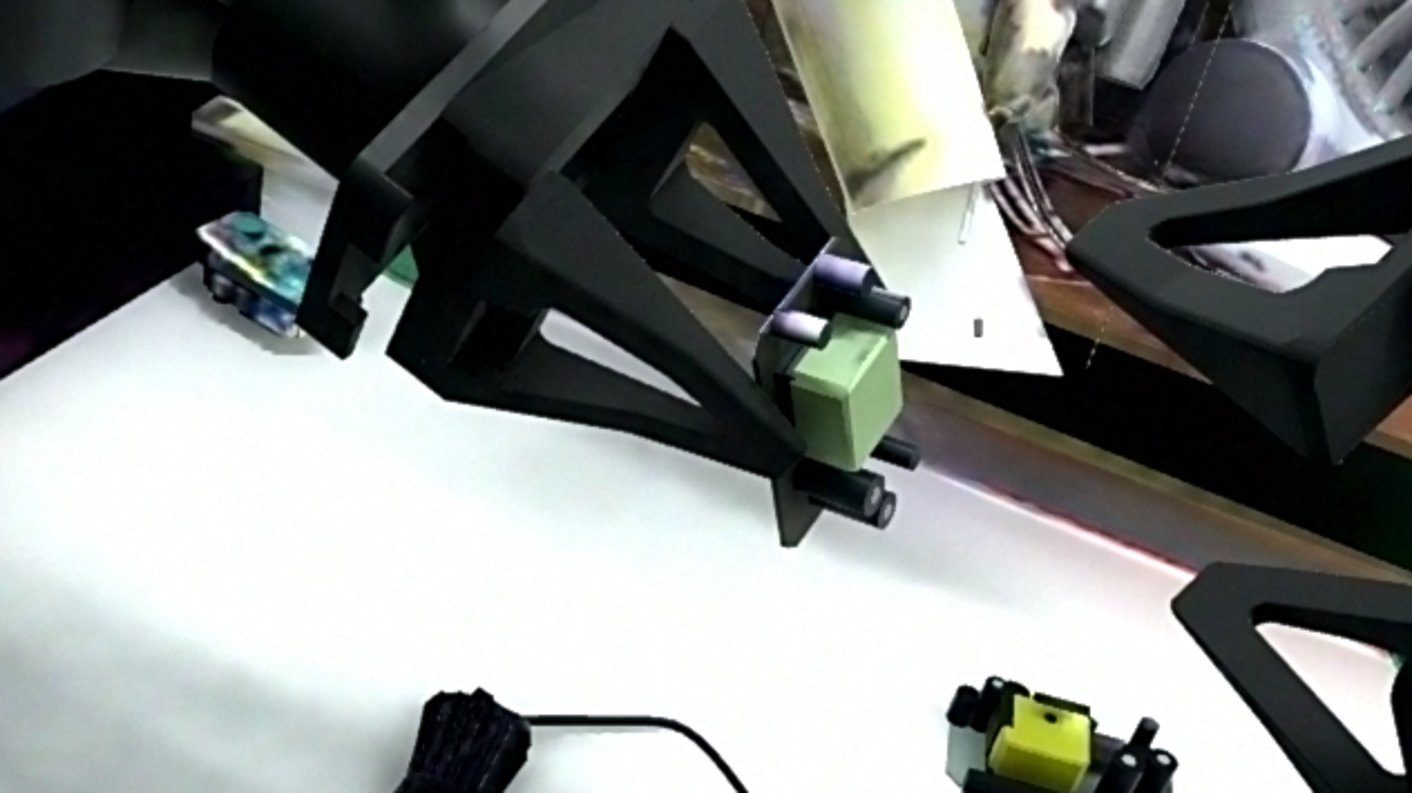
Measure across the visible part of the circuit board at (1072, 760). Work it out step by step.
Real size ≈ 6.3 cm
Edge pixels: (949, 727), (1172, 787)
Size in pixels = √((1172 − 949)² + (787 − 727)²) = 231 px
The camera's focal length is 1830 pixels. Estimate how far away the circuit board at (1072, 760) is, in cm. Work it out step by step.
Distance = focal length × real size / size in pixels = 1830 × 6.3 / 231 = 49.9 cm
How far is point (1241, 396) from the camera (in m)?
0.271
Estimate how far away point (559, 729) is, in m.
0.518
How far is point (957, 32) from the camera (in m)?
0.512
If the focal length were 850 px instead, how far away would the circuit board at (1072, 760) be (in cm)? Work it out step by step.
Distance = focal length × real size / size in pixels = 850 × 6.3 / 231 = 23.2 cm
